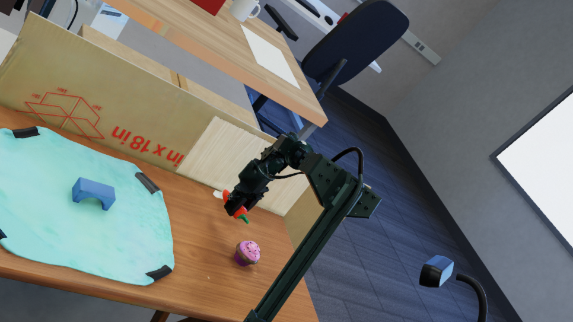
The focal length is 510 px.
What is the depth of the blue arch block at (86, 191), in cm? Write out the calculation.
Actual size ≈ 6.9 cm
Opposite edges: (71, 187), (115, 200)
Size in the image = sqrt((115 - 71)^2 + (200 - 187)^2) = 46 px
Depth = focal length * actual size / size in the image = 510 * 6.9 / 46 = 76.5 cm
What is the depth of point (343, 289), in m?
2.644
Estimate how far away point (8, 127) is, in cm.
80.8
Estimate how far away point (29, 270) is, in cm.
65.7
